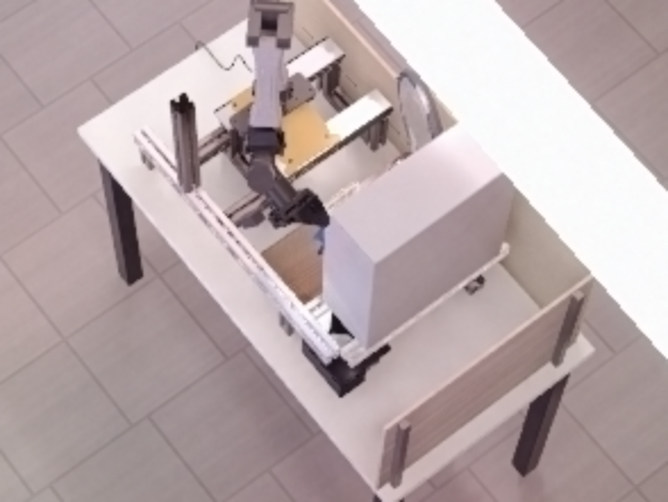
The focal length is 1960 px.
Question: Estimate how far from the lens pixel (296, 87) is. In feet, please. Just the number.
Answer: 14.2

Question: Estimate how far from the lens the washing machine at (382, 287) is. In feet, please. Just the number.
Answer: 12.8

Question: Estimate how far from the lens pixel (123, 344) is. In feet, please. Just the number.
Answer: 16.8

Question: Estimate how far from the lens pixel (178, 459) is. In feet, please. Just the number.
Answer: 16.3

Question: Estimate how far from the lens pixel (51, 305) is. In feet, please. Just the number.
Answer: 16.9

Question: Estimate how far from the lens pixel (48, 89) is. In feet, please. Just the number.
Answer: 17.9

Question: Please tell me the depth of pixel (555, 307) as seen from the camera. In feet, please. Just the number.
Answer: 12.9

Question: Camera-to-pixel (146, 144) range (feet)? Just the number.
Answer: 14.3

